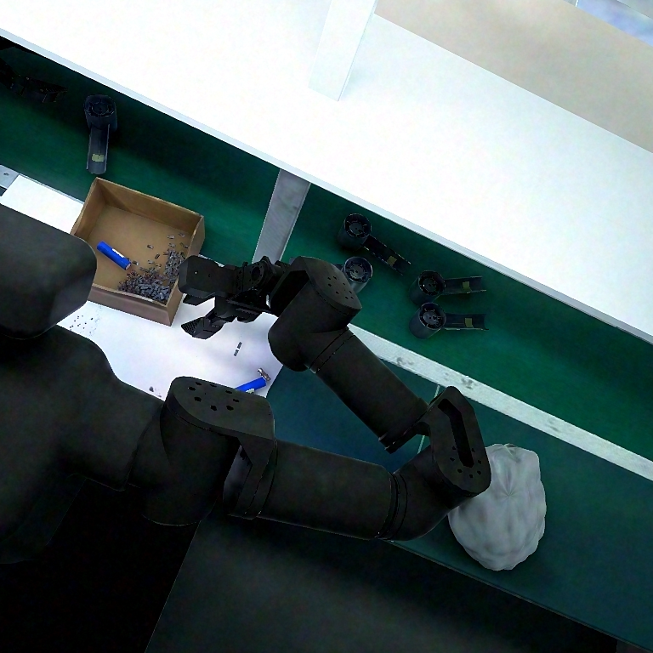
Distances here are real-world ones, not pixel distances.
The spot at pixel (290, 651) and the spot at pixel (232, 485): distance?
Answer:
roughly 1254 millimeters
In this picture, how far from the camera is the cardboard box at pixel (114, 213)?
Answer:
roughly 1166 millimeters
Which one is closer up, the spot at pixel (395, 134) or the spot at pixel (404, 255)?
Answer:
the spot at pixel (395, 134)
